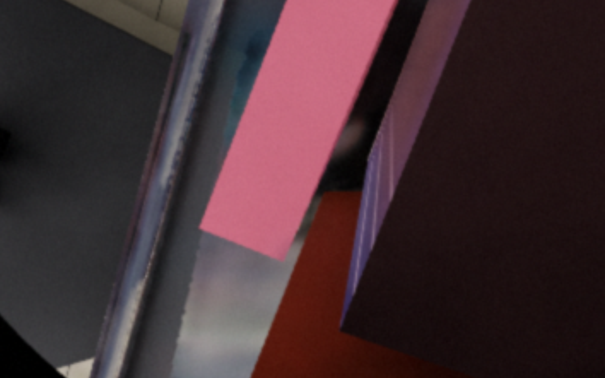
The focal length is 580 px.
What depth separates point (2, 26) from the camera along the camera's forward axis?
0.969 meters

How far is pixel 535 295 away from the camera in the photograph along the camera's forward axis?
0.141 metres

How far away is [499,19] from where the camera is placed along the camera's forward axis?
125 mm

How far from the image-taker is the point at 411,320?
0.486ft

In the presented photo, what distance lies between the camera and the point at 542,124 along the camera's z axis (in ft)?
0.425

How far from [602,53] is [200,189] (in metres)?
0.272

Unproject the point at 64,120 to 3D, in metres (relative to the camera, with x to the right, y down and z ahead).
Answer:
(-0.368, -0.111, 0.997)

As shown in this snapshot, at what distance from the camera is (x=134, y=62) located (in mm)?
954

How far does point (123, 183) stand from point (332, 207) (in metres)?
0.756

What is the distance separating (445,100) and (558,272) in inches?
2.06

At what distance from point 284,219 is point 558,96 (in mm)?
71

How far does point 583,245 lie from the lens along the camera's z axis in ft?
0.446

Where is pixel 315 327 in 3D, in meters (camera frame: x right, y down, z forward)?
(0.005, 0.045, 0.196)

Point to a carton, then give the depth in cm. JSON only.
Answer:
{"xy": [561, 204], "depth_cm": 13.4}

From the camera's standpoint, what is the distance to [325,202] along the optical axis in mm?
329

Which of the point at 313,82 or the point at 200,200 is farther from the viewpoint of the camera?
the point at 200,200
